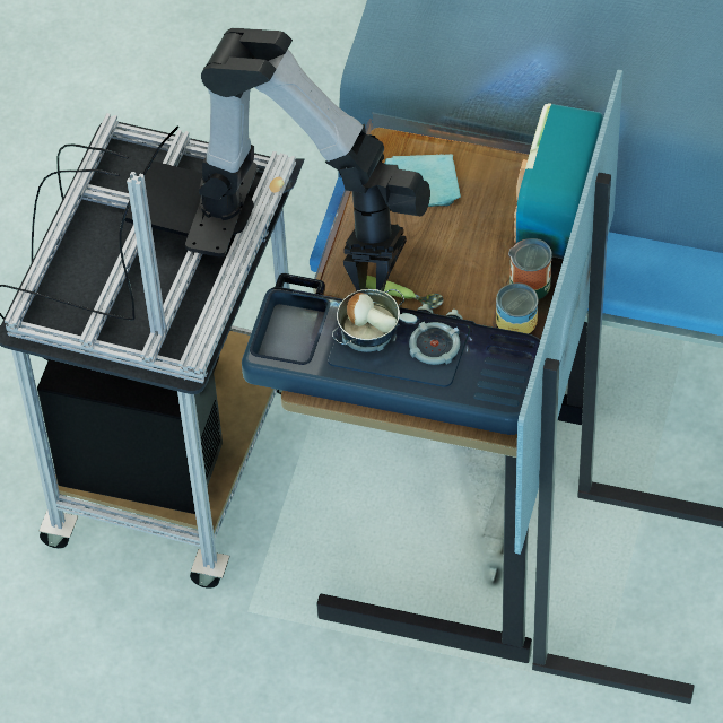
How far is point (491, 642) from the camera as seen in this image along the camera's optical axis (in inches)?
192.27

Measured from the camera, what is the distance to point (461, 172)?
4.678 meters

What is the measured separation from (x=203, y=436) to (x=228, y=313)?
37.3 cm

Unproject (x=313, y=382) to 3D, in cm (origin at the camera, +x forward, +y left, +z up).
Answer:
(438.9, 7.5, -3.3)

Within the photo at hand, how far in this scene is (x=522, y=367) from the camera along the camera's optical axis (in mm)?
4382

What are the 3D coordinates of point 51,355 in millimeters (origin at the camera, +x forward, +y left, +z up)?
(4528, 501, 10)

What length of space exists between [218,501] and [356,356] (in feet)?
2.072

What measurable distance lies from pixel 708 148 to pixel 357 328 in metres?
0.713

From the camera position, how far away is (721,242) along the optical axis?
188.93 inches

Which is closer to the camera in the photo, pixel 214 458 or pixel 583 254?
pixel 583 254

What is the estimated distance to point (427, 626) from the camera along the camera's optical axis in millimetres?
4904

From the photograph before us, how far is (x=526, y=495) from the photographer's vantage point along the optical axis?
4.302m

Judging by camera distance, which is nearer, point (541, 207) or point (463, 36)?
point (541, 207)

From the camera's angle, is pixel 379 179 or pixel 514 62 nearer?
pixel 379 179

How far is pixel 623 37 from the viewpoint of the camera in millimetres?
4712

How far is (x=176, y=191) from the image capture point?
466.0cm

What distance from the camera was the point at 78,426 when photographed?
15.667 feet

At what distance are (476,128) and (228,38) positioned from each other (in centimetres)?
62.0

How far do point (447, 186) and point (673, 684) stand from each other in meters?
0.960

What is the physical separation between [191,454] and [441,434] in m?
0.513

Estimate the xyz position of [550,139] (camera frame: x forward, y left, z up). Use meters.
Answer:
(4.508, -0.304, 0.357)
